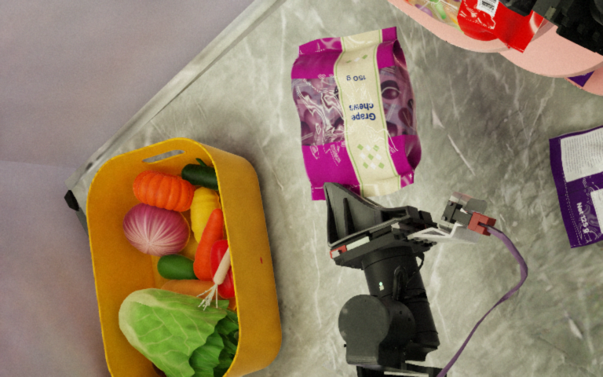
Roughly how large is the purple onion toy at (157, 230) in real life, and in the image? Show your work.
Physical span ≈ 9.0 cm
Edge pixels: (122, 223), (189, 238)
Apparent span = √((189 - 122)² + (238 - 223)²) = 69 px
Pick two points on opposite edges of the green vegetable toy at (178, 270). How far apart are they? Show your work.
Physical span ≈ 3.3 cm
Edge pixels: (178, 254), (178, 279)
Apparent span = 279 - 254 = 25 px
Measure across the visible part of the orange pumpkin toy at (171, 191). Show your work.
Physical span ≈ 7.9 cm
Edge pixels: (133, 183), (193, 197)
Apparent span = √((193 - 133)² + (197 - 183)²) = 62 px
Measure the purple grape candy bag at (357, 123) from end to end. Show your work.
Physical span ≈ 17.3 cm
Edge pixels: (343, 36), (370, 197)
Apparent span = √((370 - 343)² + (197 - 36)²) = 163 px
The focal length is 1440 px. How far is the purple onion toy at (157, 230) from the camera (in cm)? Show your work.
Depth = focal length · physical span / apparent span = 1440 · 9.0 / 69 = 187.8 cm
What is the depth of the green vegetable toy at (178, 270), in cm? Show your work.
Depth = focal length · physical span / apparent span = 1440 · 3.3 / 25 = 190.1 cm
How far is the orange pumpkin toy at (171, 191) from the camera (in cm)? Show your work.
Depth = focal length · physical span / apparent span = 1440 · 7.9 / 62 = 183.5 cm
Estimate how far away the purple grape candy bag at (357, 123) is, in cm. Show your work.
Depth = focal length · physical span / apparent span = 1440 · 17.3 / 163 = 152.8 cm
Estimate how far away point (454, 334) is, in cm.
171.0
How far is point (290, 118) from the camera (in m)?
1.85
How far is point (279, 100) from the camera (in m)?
1.86
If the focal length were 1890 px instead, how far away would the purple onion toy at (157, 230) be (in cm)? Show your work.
Depth = focal length · physical span / apparent span = 1890 · 9.0 / 69 = 246.5 cm
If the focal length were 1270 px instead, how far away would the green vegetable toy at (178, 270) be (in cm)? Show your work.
Depth = focal length · physical span / apparent span = 1270 · 3.3 / 25 = 167.6 cm
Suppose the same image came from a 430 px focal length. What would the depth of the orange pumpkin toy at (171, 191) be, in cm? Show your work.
Depth = focal length · physical span / apparent span = 430 · 7.9 / 62 = 54.8 cm
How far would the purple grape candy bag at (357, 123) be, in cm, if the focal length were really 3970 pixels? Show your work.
Depth = focal length · physical span / apparent span = 3970 · 17.3 / 163 = 421.4 cm
